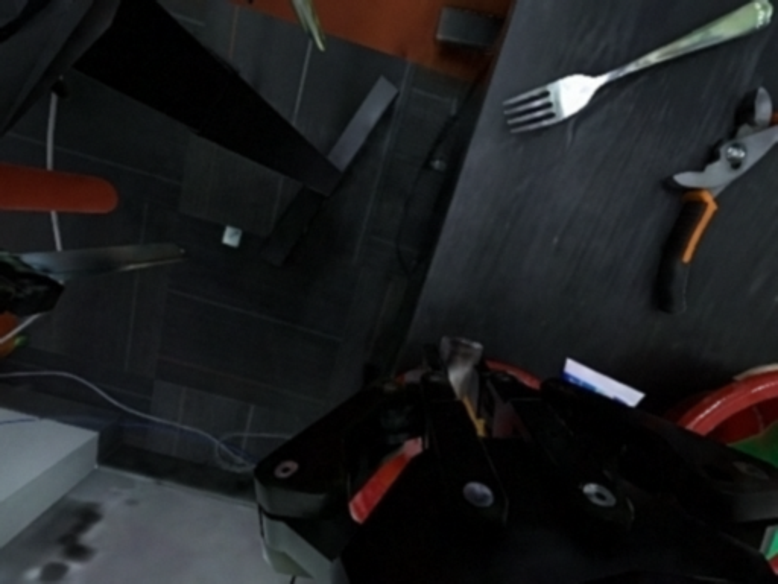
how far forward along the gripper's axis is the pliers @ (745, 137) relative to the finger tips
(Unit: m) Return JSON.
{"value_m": 0.068}

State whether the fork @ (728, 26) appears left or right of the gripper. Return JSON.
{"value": "right"}

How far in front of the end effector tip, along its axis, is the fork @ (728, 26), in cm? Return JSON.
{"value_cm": 7.6}

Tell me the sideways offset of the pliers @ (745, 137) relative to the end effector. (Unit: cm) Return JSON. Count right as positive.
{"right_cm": 20.7}

